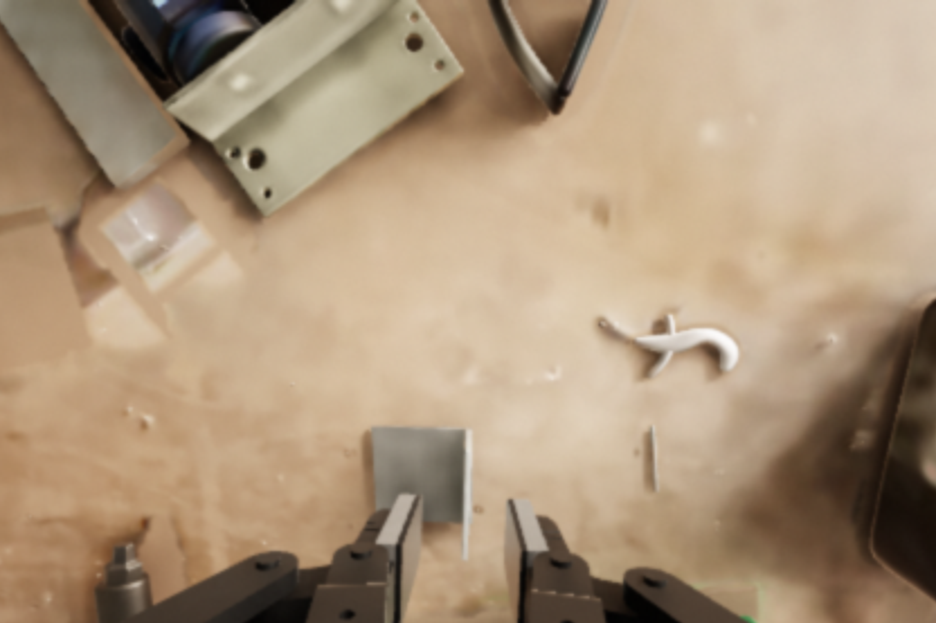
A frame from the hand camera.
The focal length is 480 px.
Question: Distance of the spot at pixel (104, 417) from the gripper fingertips in m? A rough figure will do. Digits only.
Answer: 0.16

Question: Distance of the long metal bar located at (102, 118) from the gripper fingertips in m? A rough figure will do. Digits only.
Answer: 0.20

Question: Distance of the small metal plates located at (408, 448) from the gripper fingertips in m? A rough figure will do. Digits only.
Answer: 0.06

Question: Distance of the glasses located at (554, 93) from the gripper fingertips in m? A rough figure will do. Digits only.
Answer: 0.14

Question: Distance of the spot at pixel (905, 448) from the gripper fingertips in m? A rough figure will do. Digits only.
Answer: 0.17

